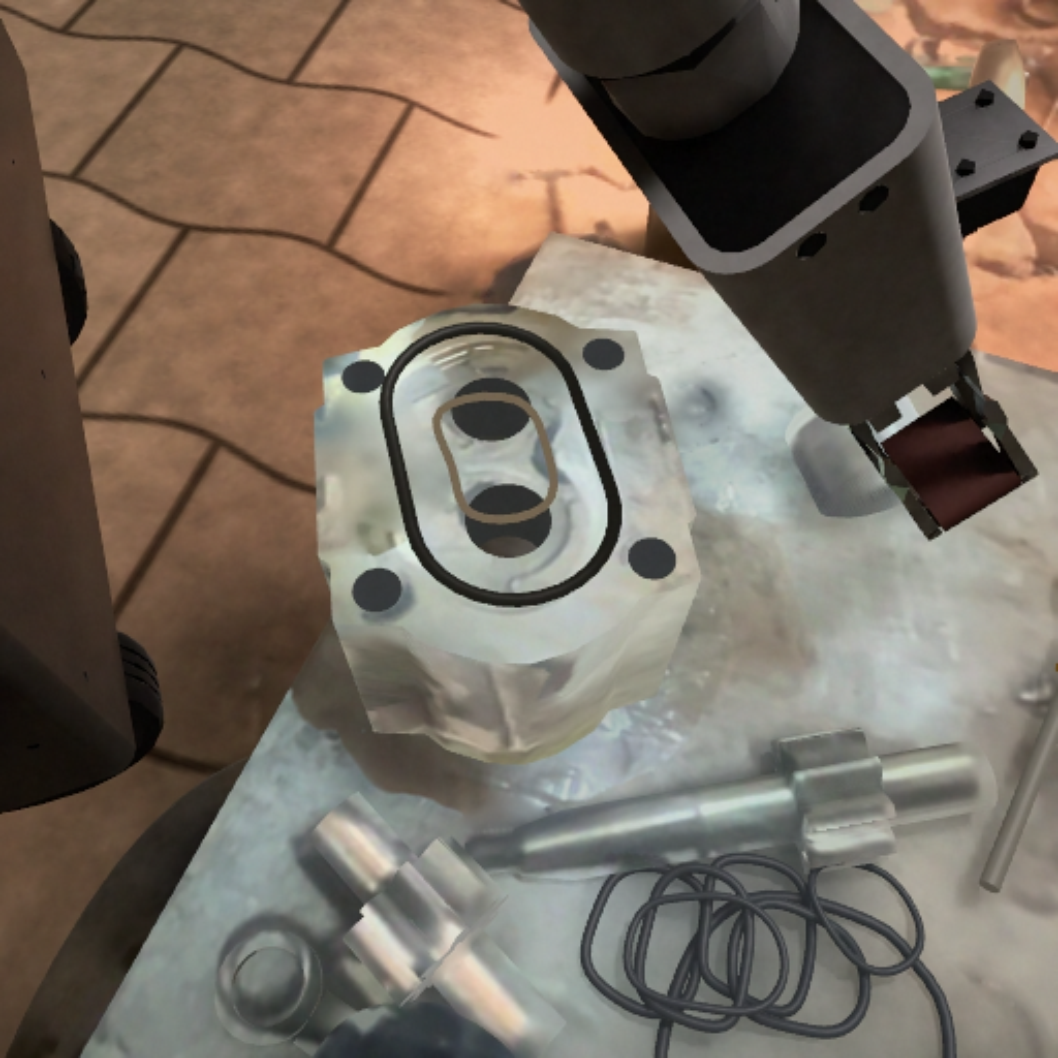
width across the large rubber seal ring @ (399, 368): 5.8 centimeters
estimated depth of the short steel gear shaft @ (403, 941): 24.0 centimeters
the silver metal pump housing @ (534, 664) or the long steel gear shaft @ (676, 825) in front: The silver metal pump housing
